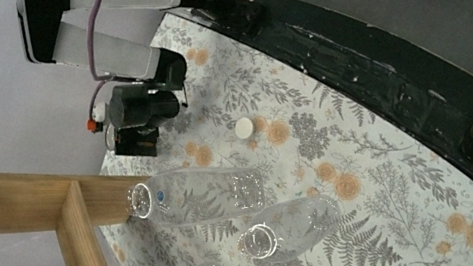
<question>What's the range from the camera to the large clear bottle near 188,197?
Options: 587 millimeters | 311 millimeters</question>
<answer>311 millimeters</answer>
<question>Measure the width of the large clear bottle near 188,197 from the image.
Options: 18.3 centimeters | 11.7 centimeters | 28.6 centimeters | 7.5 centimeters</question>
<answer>7.5 centimeters</answer>
